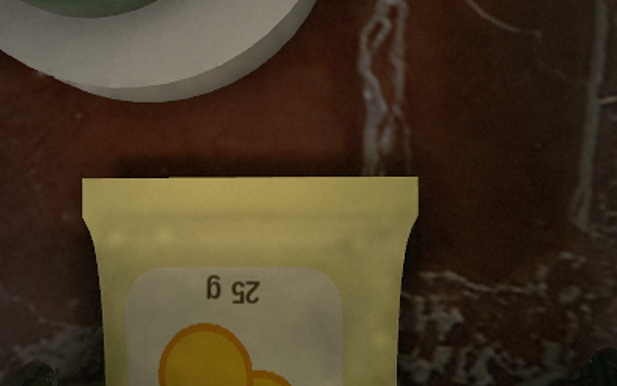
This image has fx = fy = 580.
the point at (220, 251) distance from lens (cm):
9.7
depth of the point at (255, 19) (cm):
9.5
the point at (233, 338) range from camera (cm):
9.5
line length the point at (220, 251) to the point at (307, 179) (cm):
1.9
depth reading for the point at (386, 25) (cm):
11.0
